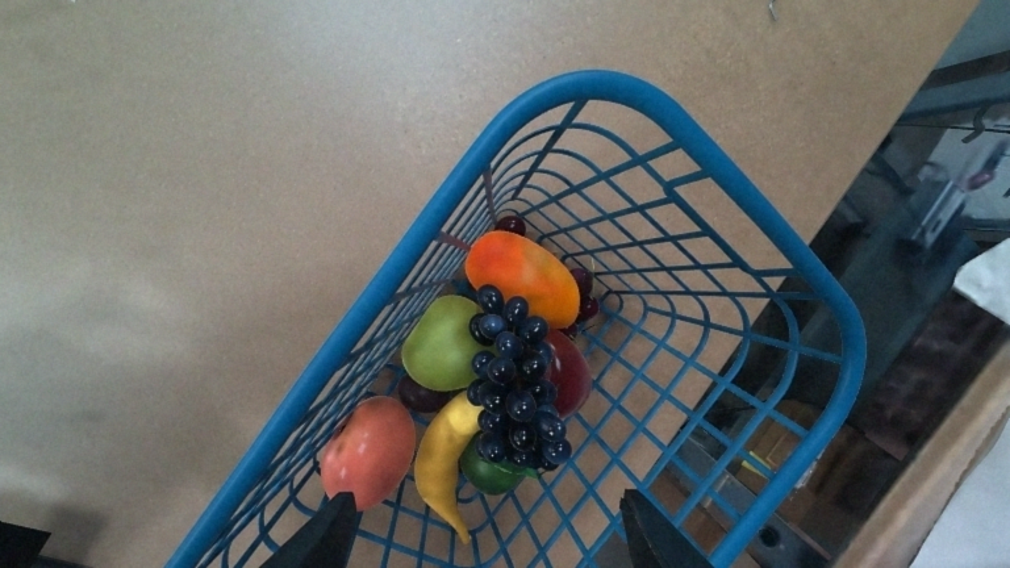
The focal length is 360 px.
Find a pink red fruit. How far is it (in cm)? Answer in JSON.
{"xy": [372, 470], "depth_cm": 23.7}
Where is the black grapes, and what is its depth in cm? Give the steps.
Pixel: (520, 427)
Edge pixels: (492, 285), (528, 477)
Apparent size = √((528 - 492)² + (477 - 285)²) = 195 px
Physical size ≈ 12.7 cm
Depth = focal length · physical size / apparent size = 360 · 12.7 / 195 = 23.4 cm
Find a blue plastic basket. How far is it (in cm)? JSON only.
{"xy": [400, 264], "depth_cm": 12.5}
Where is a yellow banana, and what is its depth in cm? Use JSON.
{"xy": [441, 483], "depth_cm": 29.7}
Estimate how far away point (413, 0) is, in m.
0.258
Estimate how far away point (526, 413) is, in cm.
19.8
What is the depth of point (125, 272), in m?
0.255
